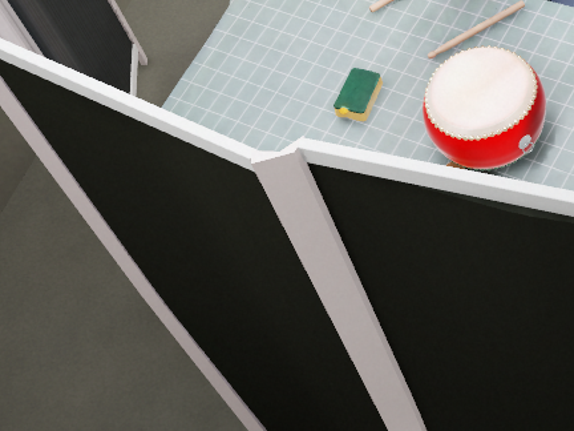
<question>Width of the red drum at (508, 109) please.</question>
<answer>I'd put it at 0.8 feet.</answer>
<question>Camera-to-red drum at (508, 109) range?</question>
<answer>I'd say 8.4 feet.</answer>
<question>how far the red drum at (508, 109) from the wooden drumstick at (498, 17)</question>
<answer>About 1.2 feet, straight-line.</answer>
